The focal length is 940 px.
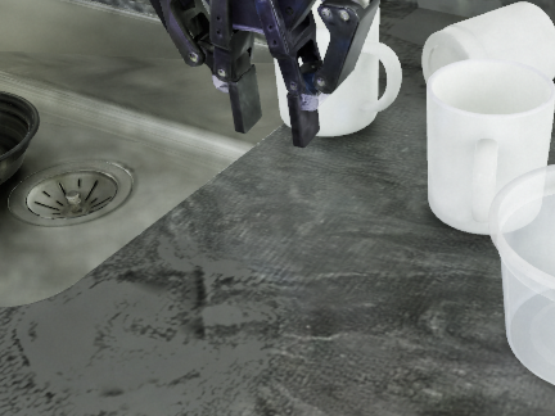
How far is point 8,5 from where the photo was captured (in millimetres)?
1050

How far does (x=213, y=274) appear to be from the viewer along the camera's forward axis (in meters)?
0.572

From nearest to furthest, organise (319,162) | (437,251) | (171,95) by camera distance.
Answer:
(437,251) < (319,162) < (171,95)

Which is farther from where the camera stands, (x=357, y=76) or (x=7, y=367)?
(x=357, y=76)

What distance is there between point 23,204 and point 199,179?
165mm

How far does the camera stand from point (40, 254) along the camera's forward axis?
855 millimetres

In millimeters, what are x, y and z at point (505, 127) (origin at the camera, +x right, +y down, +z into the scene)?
(132, -47, 533)

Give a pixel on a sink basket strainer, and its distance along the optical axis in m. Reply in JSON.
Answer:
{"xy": [62, 188], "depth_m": 0.973}

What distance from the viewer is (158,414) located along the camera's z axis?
0.482 m

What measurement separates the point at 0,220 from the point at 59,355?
1.357 ft

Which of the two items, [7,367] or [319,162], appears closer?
[7,367]

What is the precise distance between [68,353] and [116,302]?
0.147ft

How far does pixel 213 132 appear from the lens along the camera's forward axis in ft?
3.158

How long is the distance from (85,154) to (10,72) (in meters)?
0.175

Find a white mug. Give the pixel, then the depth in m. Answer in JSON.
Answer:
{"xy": [478, 98], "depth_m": 0.606}

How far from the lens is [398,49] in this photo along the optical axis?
817mm

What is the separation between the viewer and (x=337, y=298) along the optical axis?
0.544 m

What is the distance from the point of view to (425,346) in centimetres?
50.5

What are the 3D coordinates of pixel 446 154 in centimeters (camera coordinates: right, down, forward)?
(10.2, -3.2, 56.2)
